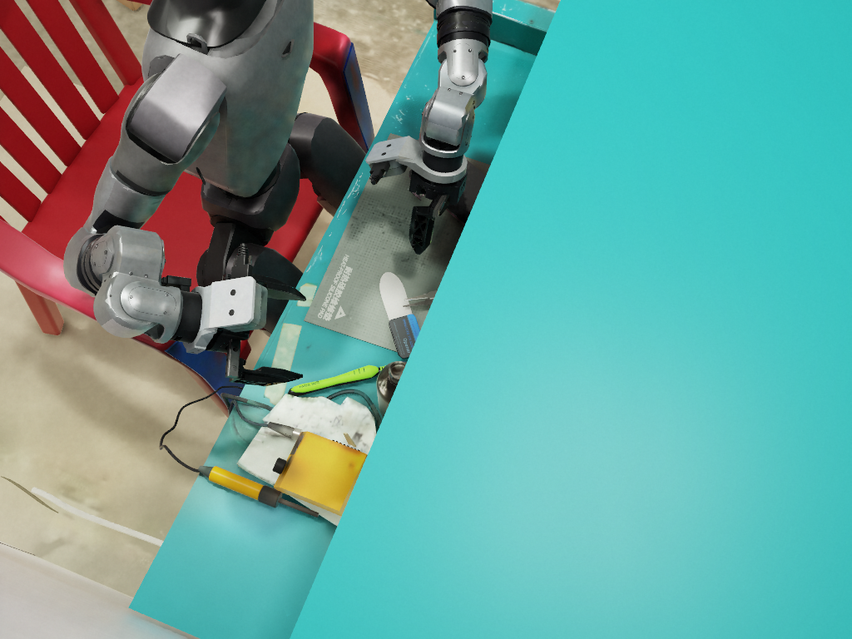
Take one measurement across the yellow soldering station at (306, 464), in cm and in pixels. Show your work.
Physical size ≈ 8.0 cm
Edge pixels: (294, 497), (319, 435)
Size in pixels = √((319 − 294)² + (497 − 435)²) = 67 px
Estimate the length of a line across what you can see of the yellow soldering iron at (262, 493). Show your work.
Physical size ≈ 16.1 cm
Edge pixels: (198, 468), (318, 515)
Size in pixels = √((318 − 198)² + (515 − 468)²) = 129 px
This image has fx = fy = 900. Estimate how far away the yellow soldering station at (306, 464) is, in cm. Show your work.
Distance = focal length × physical size ÷ size in pixels = 900 × 8.0 ÷ 67 = 107.5 cm
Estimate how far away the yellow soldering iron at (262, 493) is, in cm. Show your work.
Distance = focal length × physical size ÷ size in pixels = 900 × 16.1 ÷ 129 = 112.3 cm
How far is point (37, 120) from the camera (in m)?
1.541
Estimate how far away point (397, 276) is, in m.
1.238
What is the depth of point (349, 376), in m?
1.171
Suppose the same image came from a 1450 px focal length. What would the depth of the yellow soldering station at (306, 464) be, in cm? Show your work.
Distance = focal length × physical size ÷ size in pixels = 1450 × 8.0 ÷ 67 = 173.1 cm
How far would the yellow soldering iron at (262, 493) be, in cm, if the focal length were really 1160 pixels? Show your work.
Distance = focal length × physical size ÷ size in pixels = 1160 × 16.1 ÷ 129 = 144.8 cm
